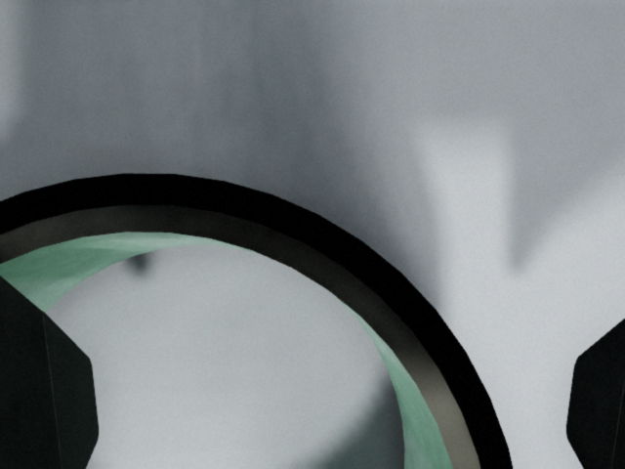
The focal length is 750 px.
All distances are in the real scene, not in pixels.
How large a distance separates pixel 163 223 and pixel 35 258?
1.8 centimetres

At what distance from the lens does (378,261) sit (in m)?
0.083

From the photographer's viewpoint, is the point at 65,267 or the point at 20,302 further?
the point at 65,267

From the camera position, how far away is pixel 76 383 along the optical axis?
0.294 ft

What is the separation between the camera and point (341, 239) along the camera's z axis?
8.3cm

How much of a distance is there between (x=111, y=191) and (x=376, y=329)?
3.3cm

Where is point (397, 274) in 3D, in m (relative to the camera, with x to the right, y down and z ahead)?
(0.009, 0.004, 0.083)

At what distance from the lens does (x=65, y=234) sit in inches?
3.25

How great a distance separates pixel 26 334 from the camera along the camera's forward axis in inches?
2.94

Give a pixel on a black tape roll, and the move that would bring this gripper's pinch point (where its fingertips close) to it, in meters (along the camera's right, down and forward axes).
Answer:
[113, 227], offset (-0.024, -0.015, -0.013)

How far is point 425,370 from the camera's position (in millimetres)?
82

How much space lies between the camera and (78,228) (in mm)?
82

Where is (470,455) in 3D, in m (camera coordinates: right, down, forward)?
(0.017, 0.024, 0.082)

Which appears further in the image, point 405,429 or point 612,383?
point 405,429

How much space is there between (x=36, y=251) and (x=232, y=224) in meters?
0.023

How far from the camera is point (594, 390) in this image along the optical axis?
0.295 feet

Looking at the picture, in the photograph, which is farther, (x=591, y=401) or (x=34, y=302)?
(x=34, y=302)

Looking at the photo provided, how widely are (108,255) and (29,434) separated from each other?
0.141 feet
